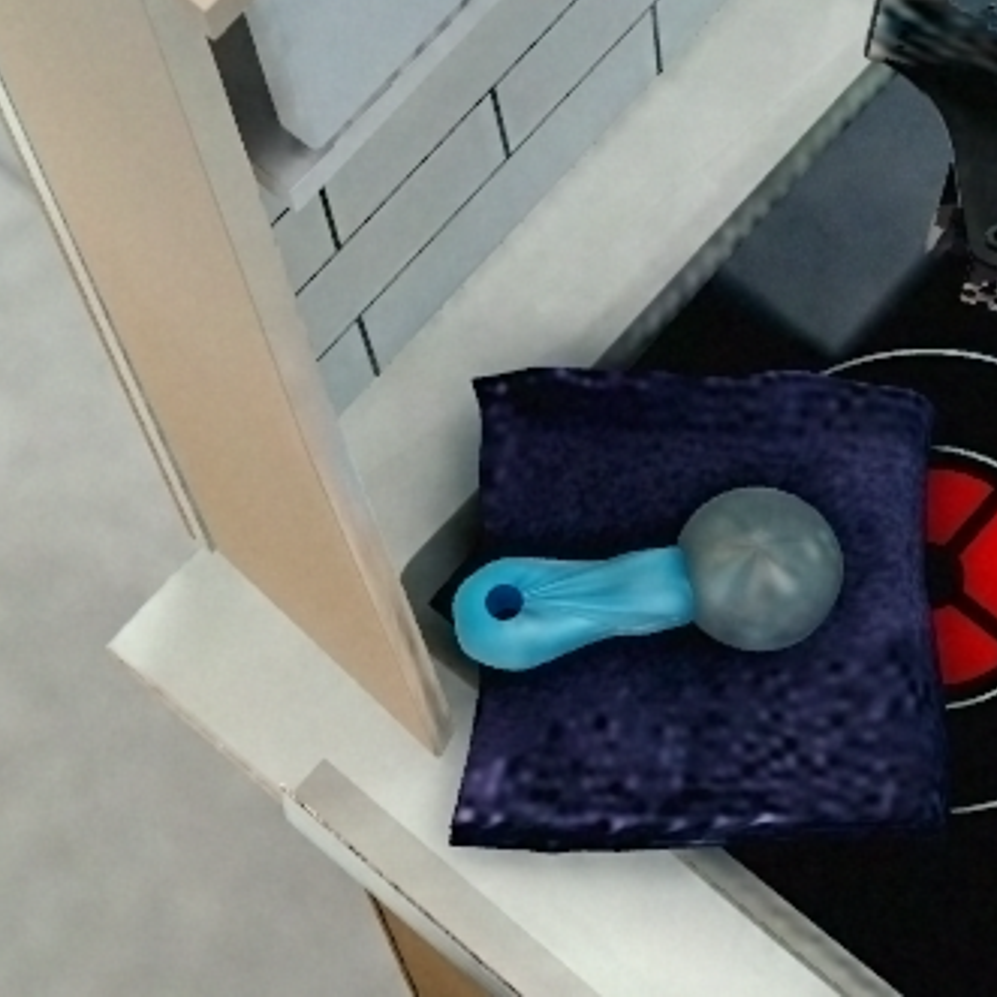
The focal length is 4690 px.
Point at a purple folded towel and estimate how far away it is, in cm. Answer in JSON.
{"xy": [853, 691], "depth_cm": 101.0}
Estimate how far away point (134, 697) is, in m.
1.75
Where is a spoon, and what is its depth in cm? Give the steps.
Position in the image: (757, 597)
Edge pixels: (455, 593), (843, 562)
Span in pixels = √((843 − 455)² + (593 − 562)²) = 389 px
Physical span ≈ 8.4 cm
Depth = focal length × physical span ÷ span in pixels = 4690 × 8.4 ÷ 389 = 101.3 cm
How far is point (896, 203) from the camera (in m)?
1.07
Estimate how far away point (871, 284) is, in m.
1.06
